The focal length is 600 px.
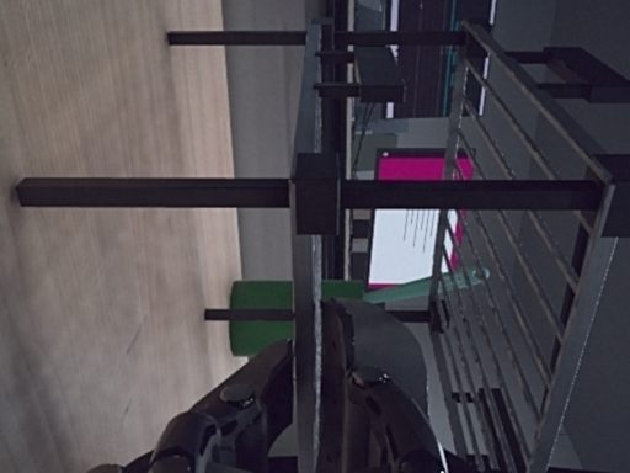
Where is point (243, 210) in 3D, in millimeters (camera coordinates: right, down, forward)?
(-192, -71, 1592)

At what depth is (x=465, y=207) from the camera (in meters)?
0.151

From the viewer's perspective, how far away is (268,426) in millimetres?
159

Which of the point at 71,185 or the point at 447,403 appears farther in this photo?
the point at 447,403

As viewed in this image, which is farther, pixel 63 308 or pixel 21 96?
pixel 63 308

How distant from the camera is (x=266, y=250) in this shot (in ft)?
5.400

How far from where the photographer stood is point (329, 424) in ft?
0.556

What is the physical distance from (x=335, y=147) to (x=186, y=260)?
83.3cm

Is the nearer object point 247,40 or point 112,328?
point 112,328

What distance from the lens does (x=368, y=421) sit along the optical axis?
13.2 cm

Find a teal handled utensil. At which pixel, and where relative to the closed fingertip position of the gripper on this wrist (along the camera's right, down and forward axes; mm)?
(410,286), offset (81, 2, 295)

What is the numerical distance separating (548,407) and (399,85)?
111mm

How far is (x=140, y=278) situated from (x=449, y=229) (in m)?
0.177

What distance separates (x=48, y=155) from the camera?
0.566ft

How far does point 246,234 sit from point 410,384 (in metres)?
1.498

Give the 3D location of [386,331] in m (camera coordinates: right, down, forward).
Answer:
(0.018, 0.023, 0.146)

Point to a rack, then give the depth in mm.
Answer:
(310,174), 144 mm

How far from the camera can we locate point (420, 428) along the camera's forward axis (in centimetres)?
11.5

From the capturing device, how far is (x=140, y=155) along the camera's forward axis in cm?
25.8
